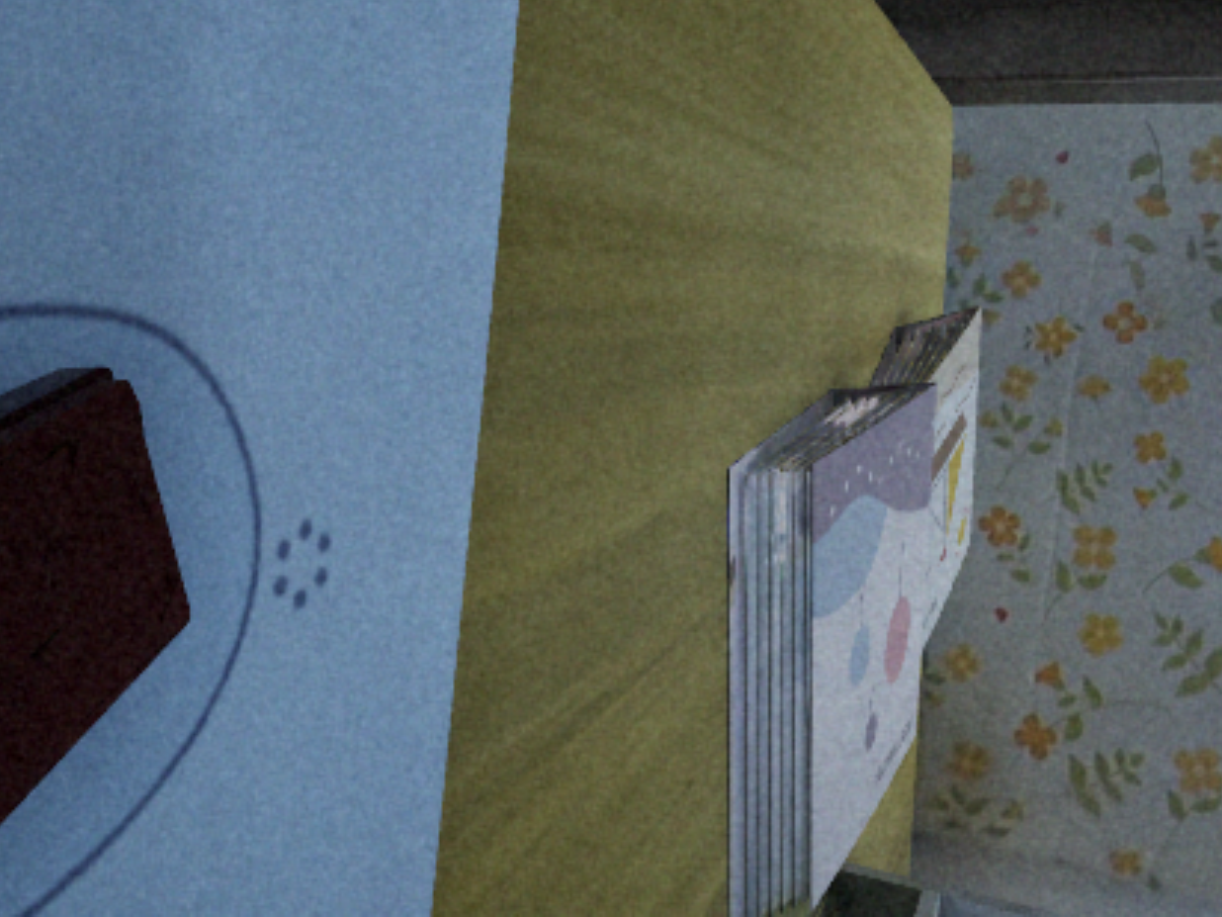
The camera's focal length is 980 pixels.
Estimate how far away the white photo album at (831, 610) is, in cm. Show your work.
Physical span ≈ 19.3 cm
Edge pixels: (831, 388), (831, 880)
Span in the image = 880 - 388 = 492 px
Distance from the camera = focal length · physical span / span in the image = 980 · 19.3 / 492 = 38.4 cm
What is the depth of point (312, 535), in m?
0.12
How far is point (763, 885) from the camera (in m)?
0.35
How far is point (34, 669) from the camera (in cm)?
6.2
